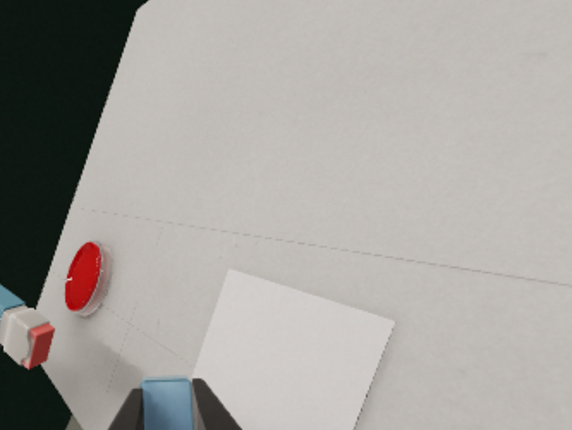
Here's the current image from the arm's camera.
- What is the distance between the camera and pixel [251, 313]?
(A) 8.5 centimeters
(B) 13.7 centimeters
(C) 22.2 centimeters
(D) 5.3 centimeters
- C
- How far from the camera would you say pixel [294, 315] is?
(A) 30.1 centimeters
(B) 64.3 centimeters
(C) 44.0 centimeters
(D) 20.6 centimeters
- D
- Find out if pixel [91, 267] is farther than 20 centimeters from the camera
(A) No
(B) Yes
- B
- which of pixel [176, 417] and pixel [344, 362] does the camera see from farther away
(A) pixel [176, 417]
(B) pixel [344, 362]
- B
